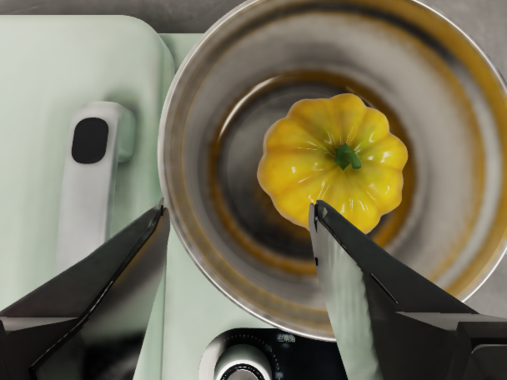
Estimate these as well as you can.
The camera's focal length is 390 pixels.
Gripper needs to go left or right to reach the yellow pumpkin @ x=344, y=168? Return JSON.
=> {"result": "right"}
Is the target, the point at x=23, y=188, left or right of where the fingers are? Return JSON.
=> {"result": "left"}
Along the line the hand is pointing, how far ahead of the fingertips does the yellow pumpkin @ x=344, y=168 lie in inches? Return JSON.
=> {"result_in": 2.8}
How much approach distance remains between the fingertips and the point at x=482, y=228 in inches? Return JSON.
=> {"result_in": 1.5}
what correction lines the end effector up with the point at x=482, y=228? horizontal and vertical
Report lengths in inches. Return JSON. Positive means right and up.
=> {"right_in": 4.2, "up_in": -1.2}
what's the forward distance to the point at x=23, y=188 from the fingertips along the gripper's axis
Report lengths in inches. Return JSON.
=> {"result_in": 3.2}
